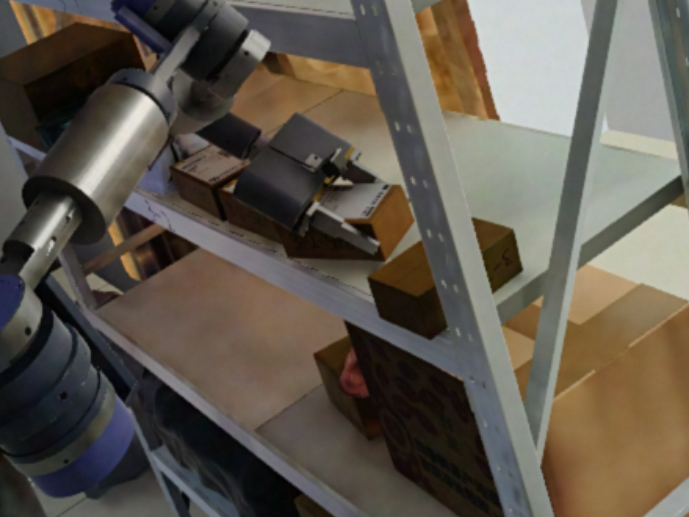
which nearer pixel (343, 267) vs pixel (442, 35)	pixel (343, 267)
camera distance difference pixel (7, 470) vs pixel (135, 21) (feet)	0.9
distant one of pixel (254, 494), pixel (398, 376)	pixel (254, 494)
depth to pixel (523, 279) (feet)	4.2
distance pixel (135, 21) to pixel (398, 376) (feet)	2.5
